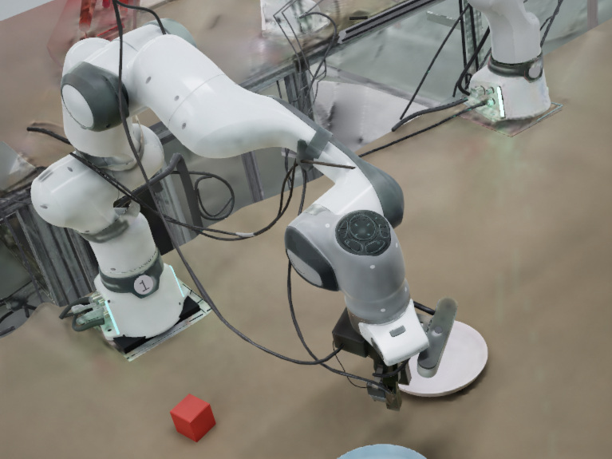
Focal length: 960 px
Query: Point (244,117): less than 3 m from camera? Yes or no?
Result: yes
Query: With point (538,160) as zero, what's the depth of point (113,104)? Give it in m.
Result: -0.77
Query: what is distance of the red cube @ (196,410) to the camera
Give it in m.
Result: 1.59
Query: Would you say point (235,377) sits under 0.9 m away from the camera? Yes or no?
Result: no
